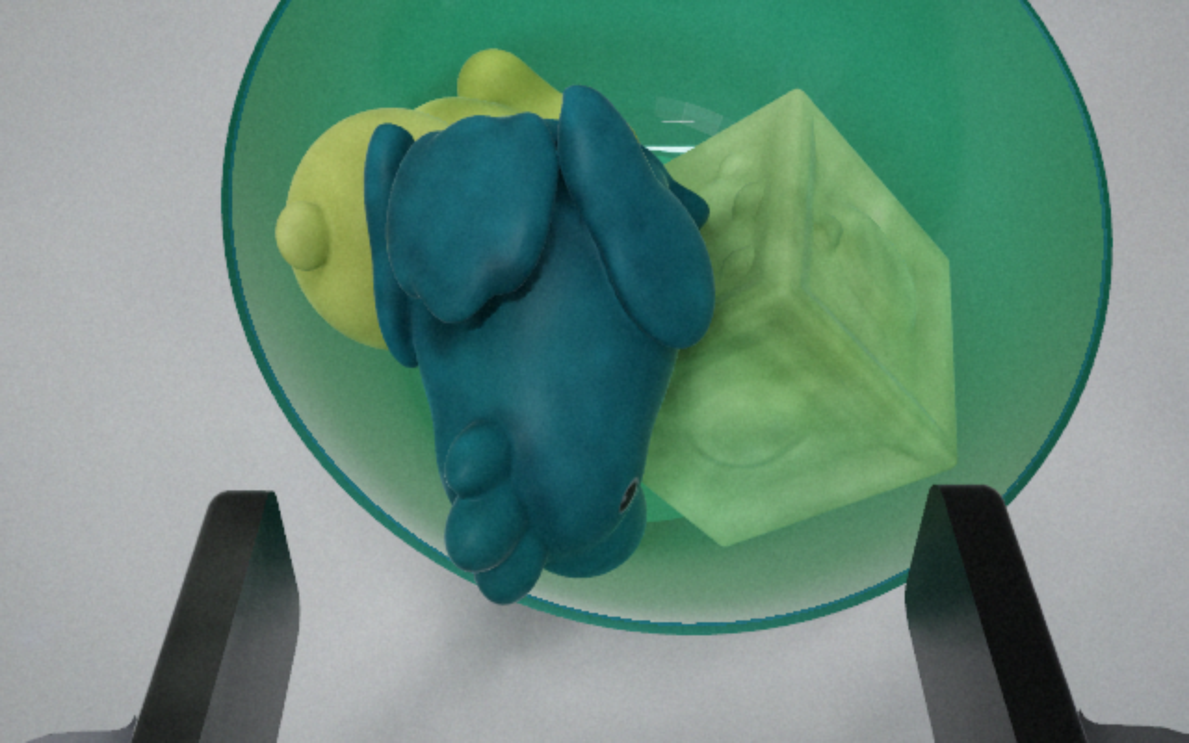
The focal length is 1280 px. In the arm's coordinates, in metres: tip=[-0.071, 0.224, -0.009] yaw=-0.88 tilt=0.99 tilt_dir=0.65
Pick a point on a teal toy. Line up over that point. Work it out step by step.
Teal toy: at (560, 229)
Spot straight below the gripper: (574, 597)
Offset right in the picture: about -0.005 m
Offset up in the picture: about 0.047 m
Picture right, in the arm's axes = (cos(yaw), sin(yaw)) = (cos(-0.88), sin(-0.88)) = (0.637, -0.771)
Picture up, in the arm's axes = (-sin(yaw), cos(yaw)) = (0.771, 0.637)
Move = offset right * picture right + offset up * picture up = -0.005 * (0.637, -0.771) + 0.047 * (0.771, 0.637) = (0.033, 0.034) m
New position = tip + move = (-0.071, 0.224) + (0.033, 0.034) = (-0.038, 0.258) m
Length of the move = sqrt(0.033^2 + 0.034^2) = 0.047 m
Lined up to begin with (within 0.02 m)? 0.047 >= 0.02, so no
